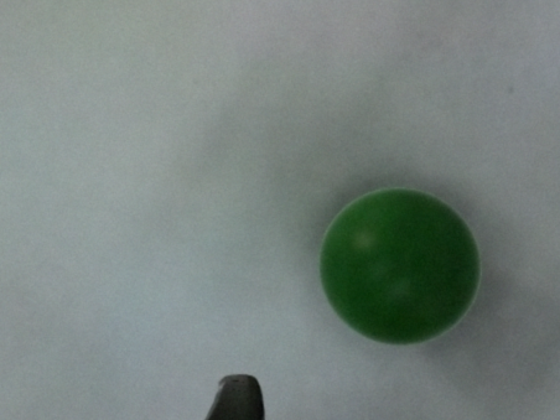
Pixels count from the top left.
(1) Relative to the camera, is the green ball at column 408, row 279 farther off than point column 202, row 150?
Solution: No
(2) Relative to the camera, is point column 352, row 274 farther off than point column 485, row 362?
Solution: No
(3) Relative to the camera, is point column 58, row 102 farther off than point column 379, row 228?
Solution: Yes
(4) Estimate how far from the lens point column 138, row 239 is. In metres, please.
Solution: 0.20 m
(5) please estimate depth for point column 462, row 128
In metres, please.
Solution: 0.21 m
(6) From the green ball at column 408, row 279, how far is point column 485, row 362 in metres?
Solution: 0.07 m
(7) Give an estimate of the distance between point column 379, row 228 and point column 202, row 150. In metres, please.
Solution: 0.06 m
